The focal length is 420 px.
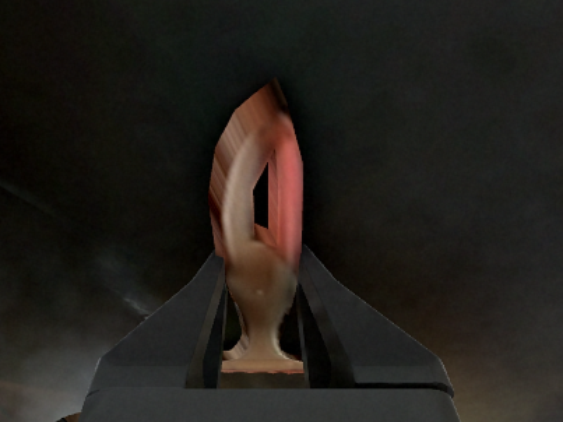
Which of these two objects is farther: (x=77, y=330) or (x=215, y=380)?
(x=77, y=330)

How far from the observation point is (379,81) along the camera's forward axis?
4.62 inches

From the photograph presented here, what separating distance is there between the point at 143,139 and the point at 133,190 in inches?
0.87

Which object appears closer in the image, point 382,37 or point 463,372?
point 382,37

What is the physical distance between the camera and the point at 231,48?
4.28 inches

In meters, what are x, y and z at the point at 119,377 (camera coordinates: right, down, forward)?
(-0.031, 0.032, 0.078)

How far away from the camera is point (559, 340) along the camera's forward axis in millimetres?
220

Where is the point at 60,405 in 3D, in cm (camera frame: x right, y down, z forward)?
(-14.6, 12.9, 26.7)

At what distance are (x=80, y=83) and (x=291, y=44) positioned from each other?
0.06 m

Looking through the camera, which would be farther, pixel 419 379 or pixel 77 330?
pixel 77 330

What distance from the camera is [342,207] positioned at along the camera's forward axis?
0.15m

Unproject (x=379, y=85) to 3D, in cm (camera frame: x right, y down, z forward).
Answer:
(2.6, -3.4, 11.8)

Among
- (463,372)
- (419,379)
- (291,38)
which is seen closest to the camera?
(419,379)

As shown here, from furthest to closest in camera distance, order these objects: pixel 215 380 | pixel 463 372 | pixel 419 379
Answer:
pixel 463 372
pixel 215 380
pixel 419 379

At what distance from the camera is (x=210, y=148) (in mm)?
130

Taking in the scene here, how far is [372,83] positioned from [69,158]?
0.09 meters

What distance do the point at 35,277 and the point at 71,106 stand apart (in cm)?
9.0

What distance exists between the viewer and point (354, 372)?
0.273ft

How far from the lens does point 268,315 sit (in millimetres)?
163

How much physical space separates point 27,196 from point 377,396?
5.04 inches

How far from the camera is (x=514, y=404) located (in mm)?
278

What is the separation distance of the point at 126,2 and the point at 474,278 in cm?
16.3

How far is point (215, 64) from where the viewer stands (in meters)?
0.11
